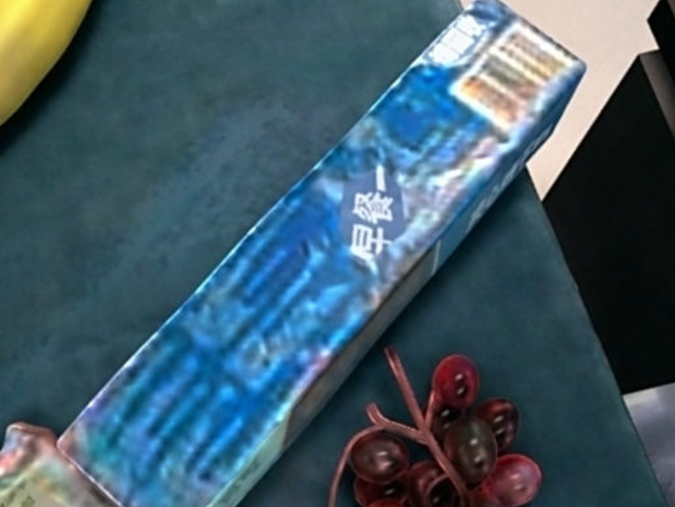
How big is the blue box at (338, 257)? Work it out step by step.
True span ≈ 20.5 cm
Endpoints: (117, 505), (541, 30)
Apparent span = sqrt((541 - 117)^2 + (505 - 30)^2) = 637 px
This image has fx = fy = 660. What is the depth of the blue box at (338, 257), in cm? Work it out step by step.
Depth = focal length * true span / apparent span = 660 * 20.5 / 637 = 21.2 cm
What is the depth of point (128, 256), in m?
0.266
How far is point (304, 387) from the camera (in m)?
0.200
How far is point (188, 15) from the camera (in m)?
0.297
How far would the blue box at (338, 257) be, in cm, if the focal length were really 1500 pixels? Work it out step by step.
Depth = focal length * true span / apparent span = 1500 * 20.5 / 637 = 48.3 cm
